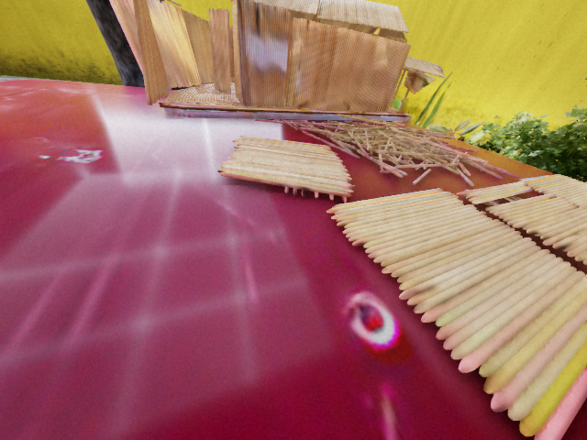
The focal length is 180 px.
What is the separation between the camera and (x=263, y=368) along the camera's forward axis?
33 mm

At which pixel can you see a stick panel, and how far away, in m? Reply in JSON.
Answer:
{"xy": [535, 318], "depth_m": 0.045}

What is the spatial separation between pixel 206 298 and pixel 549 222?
0.136 meters

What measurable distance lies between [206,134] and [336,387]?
0.474ft

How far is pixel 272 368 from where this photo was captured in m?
0.033

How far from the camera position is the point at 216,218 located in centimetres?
6.2

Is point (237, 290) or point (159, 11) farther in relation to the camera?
point (159, 11)

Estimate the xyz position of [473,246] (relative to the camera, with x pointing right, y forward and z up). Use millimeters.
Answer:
(62, 62, -9)

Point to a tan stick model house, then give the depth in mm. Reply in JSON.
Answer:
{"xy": [285, 52], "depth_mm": 156}

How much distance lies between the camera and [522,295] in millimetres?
49

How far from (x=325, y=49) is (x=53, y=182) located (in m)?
0.215

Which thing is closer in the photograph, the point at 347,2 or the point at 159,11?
the point at 159,11

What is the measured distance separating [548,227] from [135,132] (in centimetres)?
21.4

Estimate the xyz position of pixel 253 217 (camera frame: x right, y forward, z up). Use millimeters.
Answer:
(-14, 64, 1)

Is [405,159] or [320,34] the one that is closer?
[405,159]

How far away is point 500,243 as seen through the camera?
0.213 ft

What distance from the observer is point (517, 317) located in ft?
0.145

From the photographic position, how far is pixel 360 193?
86mm

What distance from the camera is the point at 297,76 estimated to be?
17.6 cm
